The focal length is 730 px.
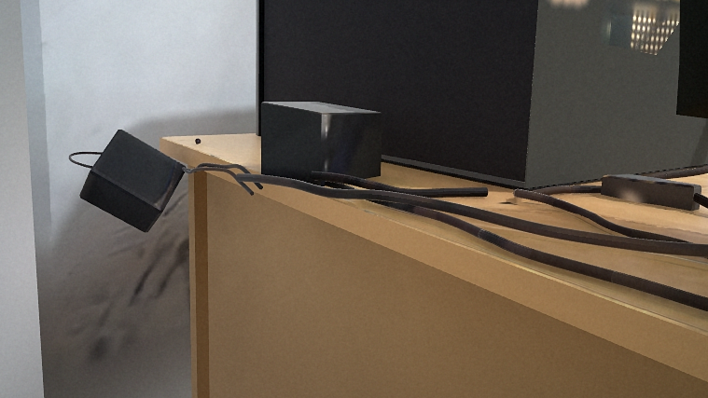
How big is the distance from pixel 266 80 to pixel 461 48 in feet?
0.99

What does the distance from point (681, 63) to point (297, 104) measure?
277mm

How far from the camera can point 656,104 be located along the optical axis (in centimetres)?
62.1

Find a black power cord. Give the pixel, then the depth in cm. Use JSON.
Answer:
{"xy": [642, 189], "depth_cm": 50.7}

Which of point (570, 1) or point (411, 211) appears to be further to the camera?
point (570, 1)

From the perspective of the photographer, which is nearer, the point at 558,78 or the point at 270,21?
the point at 558,78

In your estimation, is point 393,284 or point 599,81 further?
point 599,81

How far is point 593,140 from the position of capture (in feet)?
1.89

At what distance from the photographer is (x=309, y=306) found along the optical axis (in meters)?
0.63

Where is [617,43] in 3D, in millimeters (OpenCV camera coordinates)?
(208, -123, 573)

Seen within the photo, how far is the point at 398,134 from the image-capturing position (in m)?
0.64

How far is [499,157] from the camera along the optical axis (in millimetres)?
552

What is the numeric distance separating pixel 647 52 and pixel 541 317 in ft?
1.00

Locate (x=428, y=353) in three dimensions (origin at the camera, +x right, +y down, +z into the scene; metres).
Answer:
(0.051, 0.105, 0.495)

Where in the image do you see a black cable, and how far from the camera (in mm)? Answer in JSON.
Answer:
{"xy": [539, 195], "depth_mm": 489}

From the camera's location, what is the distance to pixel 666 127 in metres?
0.64

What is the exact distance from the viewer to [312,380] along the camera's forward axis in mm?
637

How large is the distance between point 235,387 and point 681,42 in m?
0.56

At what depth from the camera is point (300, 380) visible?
656 mm
